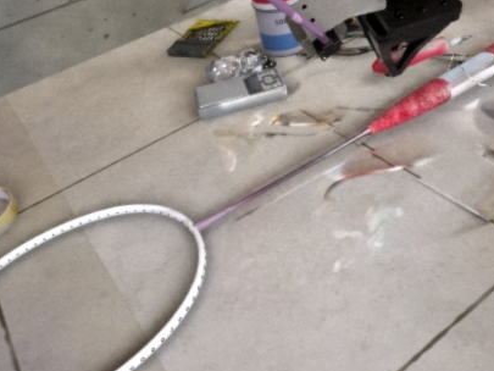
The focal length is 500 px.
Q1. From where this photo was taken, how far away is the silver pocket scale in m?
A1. 0.646 m

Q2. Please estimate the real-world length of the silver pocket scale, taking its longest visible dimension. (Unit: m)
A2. 0.117 m

